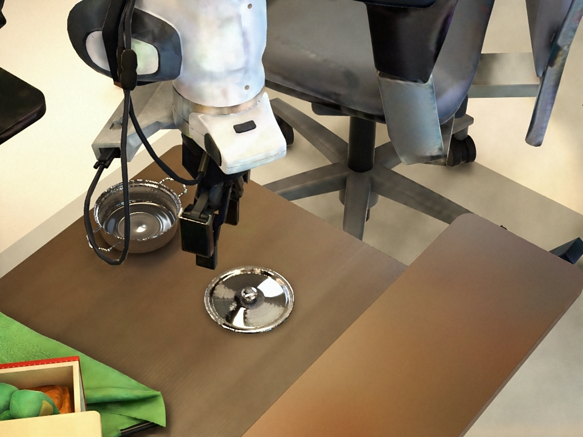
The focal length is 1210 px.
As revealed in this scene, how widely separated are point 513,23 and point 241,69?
6.526ft

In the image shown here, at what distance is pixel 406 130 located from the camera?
71.24 inches

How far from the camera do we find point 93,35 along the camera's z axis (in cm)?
107.4

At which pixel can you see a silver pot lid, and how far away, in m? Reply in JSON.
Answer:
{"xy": [246, 297], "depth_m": 1.314}

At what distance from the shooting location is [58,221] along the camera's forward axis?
2427 millimetres

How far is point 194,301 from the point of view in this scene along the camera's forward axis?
1.32 meters

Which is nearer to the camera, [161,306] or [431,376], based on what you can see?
[431,376]

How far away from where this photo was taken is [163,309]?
1.32m

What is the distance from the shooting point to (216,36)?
1057mm

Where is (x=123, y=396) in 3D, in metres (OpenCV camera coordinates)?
(-0.167, 0.178, 1.206)

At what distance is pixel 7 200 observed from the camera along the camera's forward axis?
2470mm

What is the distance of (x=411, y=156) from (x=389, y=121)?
0.08 metres

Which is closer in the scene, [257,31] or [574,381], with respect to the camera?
[257,31]

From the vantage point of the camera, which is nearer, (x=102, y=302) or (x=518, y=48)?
(x=102, y=302)

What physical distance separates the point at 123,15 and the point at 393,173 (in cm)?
128.6

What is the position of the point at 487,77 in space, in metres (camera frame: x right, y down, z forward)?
(0.336, -0.242, 2.068)

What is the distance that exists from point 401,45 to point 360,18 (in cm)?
33.3

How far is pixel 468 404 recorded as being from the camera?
107.9 centimetres
